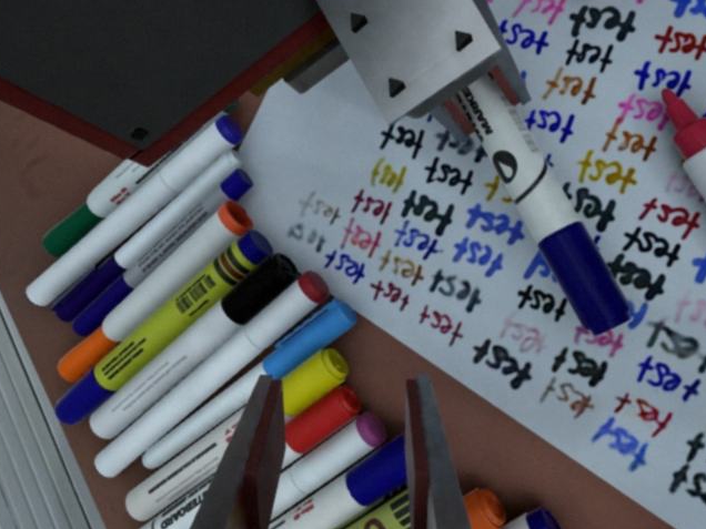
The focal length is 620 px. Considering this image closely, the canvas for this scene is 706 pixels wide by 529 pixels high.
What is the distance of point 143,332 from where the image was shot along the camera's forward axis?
0.997 ft

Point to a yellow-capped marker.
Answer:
(177,485)

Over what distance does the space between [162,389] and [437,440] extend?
196 mm

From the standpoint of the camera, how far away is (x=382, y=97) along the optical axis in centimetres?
13.0

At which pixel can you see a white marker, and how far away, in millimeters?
[130, 219], 316 millimeters

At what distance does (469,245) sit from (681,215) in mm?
79

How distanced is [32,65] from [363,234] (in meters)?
0.161

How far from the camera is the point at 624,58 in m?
0.230

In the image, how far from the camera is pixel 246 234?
28.4cm

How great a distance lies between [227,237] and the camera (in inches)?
11.40

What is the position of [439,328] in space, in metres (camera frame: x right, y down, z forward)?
(0.036, 0.027, 0.258)

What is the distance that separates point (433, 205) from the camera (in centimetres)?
26.0

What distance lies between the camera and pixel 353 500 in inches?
10.07

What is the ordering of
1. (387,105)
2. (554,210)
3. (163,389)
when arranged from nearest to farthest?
1. (387,105)
2. (554,210)
3. (163,389)

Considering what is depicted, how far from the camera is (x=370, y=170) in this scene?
27.3cm

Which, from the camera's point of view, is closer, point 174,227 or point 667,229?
point 667,229

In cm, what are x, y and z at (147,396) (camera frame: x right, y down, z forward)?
(-10.0, 6.4, 30.6)

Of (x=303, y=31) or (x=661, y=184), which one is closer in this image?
(x=303, y=31)

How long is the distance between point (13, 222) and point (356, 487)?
258 mm

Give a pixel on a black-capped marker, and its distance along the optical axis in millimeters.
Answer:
[104,423], 314 millimeters
